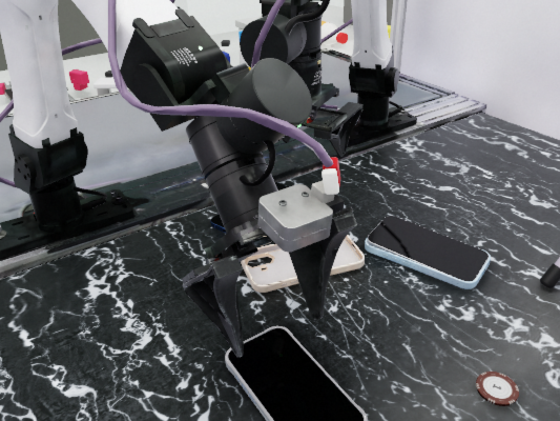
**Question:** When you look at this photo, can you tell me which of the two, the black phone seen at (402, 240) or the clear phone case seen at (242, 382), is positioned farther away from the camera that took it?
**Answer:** black phone

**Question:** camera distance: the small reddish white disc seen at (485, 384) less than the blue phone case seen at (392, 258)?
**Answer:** yes

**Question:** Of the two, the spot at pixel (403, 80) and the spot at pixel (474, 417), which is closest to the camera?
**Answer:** spot at pixel (474, 417)

